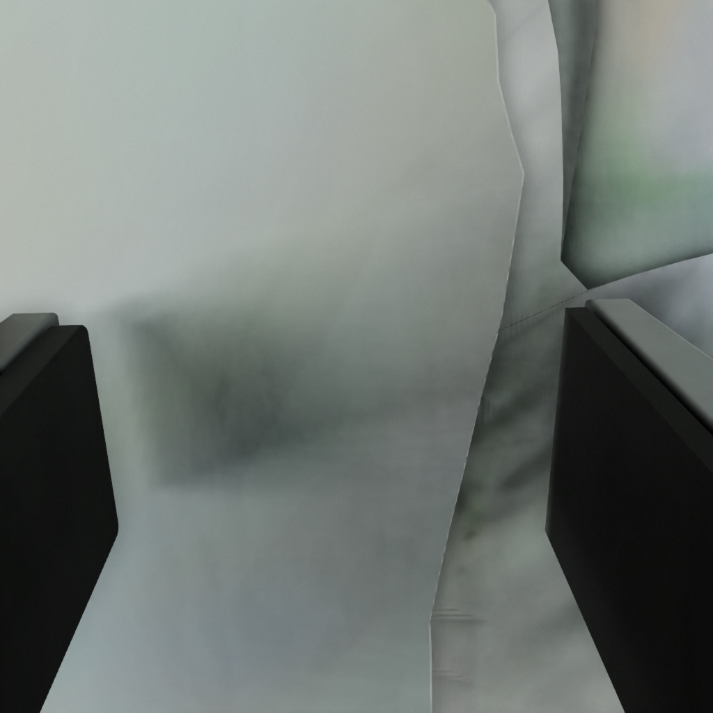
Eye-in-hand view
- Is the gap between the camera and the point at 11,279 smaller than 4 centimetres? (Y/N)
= N
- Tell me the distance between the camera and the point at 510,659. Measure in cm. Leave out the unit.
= 11.6
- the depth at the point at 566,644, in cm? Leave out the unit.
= 11.8
